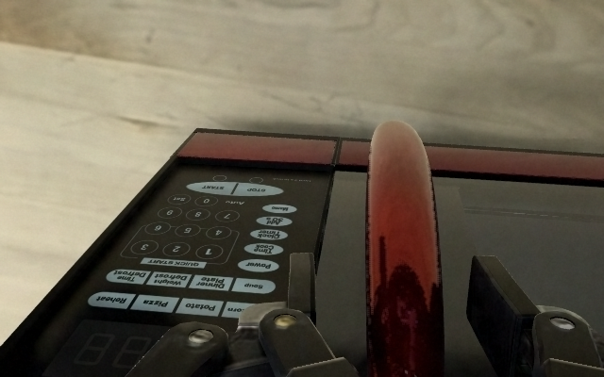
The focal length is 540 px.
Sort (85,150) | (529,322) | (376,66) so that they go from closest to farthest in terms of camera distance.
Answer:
1. (529,322)
2. (376,66)
3. (85,150)

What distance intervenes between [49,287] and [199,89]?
240mm

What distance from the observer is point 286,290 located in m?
0.218

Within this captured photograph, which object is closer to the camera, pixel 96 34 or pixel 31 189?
pixel 96 34

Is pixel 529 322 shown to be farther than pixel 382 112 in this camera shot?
No

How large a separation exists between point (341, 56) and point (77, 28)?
0.609ft

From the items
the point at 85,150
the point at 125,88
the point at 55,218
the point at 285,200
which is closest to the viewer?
the point at 285,200

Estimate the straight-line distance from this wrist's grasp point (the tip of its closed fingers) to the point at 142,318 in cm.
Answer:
9.3

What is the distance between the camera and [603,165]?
0.324 meters

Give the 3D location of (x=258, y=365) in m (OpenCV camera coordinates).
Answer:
(-0.009, 0.038, 0.116)

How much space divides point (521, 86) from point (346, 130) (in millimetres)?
119

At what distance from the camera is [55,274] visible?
0.477m

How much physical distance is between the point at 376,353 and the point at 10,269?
1.433 feet

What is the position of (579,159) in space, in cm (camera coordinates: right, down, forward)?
(16.9, -1.7, 33.1)

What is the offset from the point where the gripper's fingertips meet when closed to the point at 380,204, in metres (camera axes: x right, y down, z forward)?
(0.000, -0.023, 0.016)

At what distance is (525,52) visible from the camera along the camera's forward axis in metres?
0.349

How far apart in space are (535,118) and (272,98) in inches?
7.06

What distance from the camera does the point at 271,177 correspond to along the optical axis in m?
0.312

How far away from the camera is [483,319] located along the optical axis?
150 mm

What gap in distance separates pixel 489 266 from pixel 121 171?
13.17 inches

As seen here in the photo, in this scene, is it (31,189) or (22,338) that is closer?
(22,338)

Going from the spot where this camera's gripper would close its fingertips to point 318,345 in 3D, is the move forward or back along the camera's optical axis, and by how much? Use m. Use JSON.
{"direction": "back", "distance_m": 0.059}

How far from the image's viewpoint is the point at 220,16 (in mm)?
365

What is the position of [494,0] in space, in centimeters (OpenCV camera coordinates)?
(12.0, -11.7, 33.9)

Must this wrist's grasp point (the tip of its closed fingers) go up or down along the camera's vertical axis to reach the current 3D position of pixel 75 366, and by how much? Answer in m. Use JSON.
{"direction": "down", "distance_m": 0.030}

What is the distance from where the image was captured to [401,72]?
1.196 feet

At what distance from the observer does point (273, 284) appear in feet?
0.726
